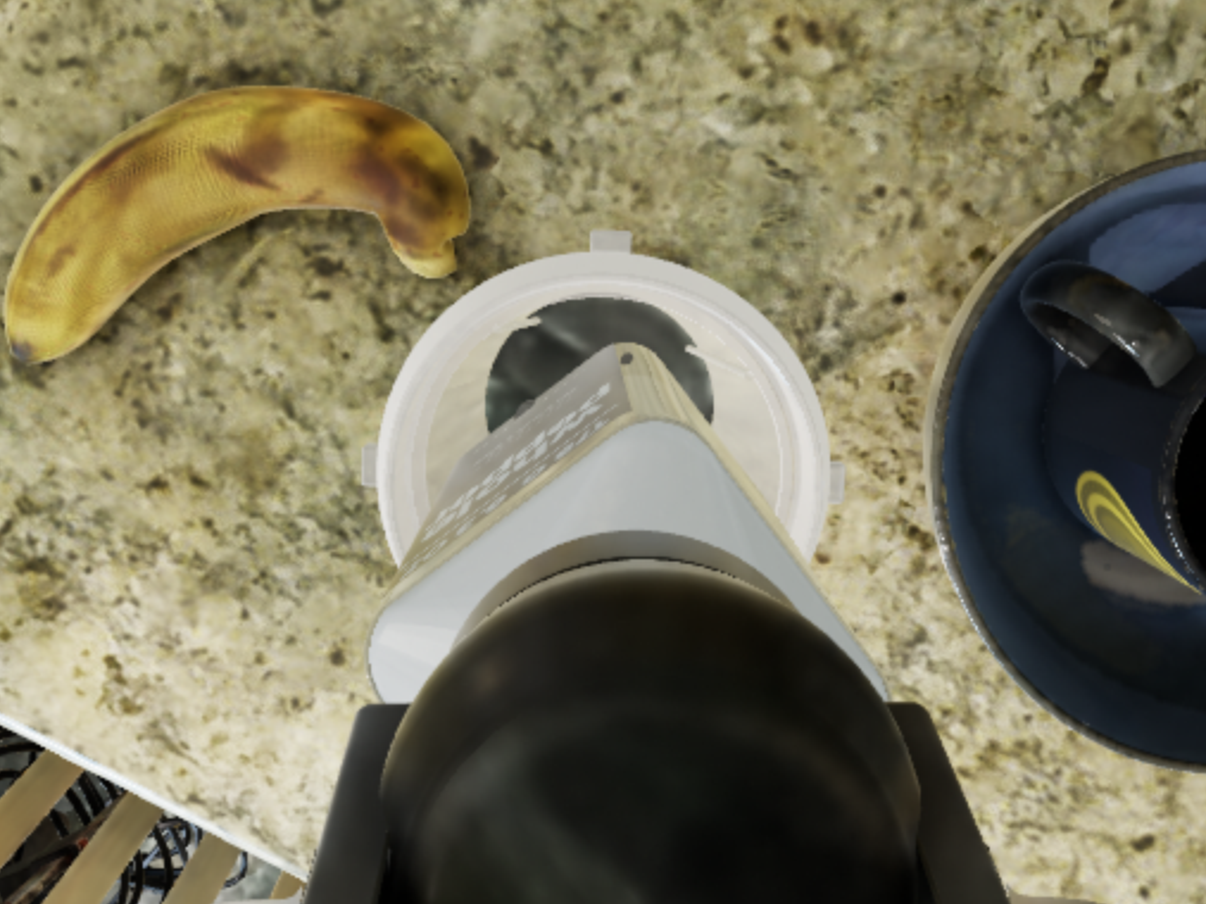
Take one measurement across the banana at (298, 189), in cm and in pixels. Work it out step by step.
Actual size ≈ 14.2 cm
Edge pixels: (19, 249), (454, 156)
Apparent size = sqrt((454 - 19)^2 + (249 - 156)^2) = 445 px
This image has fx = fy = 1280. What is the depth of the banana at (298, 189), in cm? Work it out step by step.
Depth = focal length * actual size / apparent size = 1280 * 14.2 / 445 = 40.8 cm
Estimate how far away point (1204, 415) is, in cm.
42.6
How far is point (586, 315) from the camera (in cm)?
40.6
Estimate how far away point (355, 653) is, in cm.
45.5
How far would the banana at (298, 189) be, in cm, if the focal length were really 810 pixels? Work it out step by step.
Depth = focal length * actual size / apparent size = 810 * 14.2 / 445 = 25.8 cm
